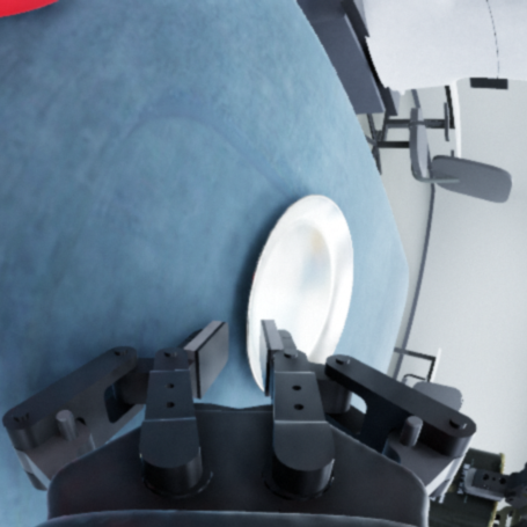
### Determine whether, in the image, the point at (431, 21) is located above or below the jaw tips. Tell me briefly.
The point at (431, 21) appears above the jaw tips in the image.

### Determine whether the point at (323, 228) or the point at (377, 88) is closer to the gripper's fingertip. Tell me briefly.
That would be the point at (323, 228).

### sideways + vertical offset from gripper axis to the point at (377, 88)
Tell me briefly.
It's 15.9 centimeters right and 21.6 centimeters up.

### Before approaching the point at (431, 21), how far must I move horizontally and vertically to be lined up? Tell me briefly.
Shift 18.9 centimeters right and 27.1 centimeters up.

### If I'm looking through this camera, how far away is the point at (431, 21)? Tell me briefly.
That's 20.5 centimeters.

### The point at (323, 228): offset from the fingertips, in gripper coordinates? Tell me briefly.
Move 6.0 centimeters right, 5.0 centimeters up and 8.7 centimeters forward.

